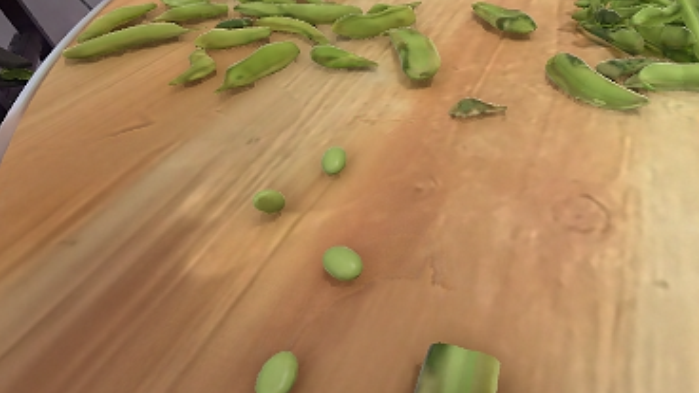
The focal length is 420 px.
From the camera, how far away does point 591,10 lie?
0.669 feet

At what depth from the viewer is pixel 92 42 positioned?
0.938 feet

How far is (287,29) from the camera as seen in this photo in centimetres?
26.9

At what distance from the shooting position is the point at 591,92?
0.165 meters
